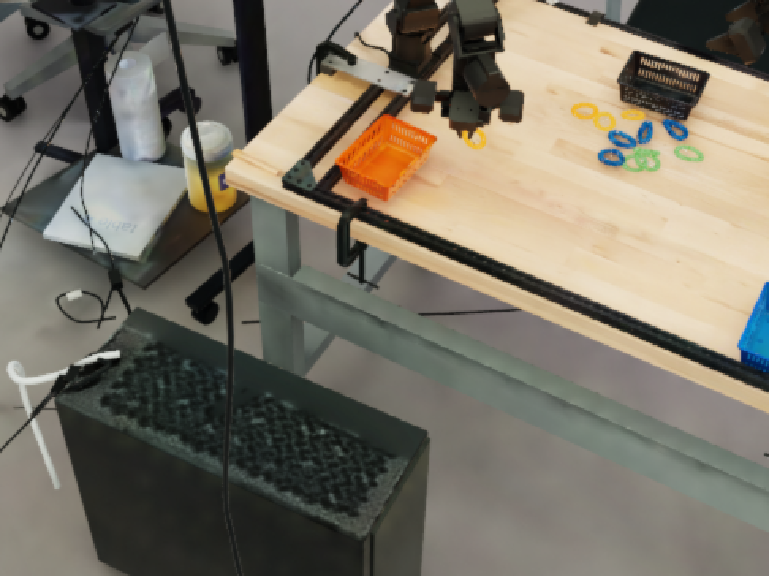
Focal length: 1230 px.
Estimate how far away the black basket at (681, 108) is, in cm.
240.1
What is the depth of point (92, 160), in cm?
313.1
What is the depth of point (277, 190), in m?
2.096
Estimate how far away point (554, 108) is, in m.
2.313
